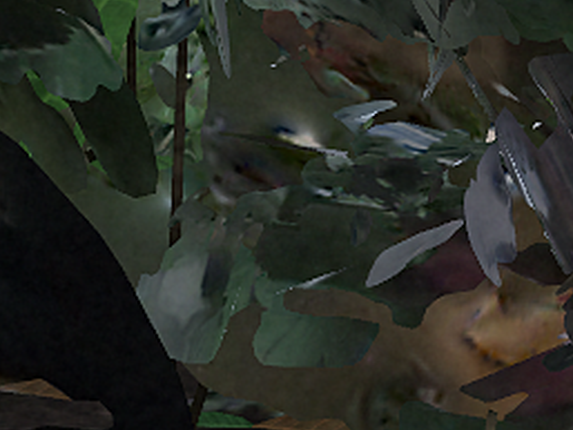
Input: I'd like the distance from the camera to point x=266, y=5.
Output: Approx. 32.0 inches.
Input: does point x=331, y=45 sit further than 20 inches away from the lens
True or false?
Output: True.
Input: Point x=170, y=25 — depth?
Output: Approx. 34.1 inches.
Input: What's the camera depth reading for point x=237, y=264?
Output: Approx. 33.3 inches.
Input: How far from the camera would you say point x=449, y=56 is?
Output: Approx. 33.6 inches.
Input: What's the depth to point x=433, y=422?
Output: Approx. 32.6 inches.
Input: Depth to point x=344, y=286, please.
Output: Approx. 32.5 inches.
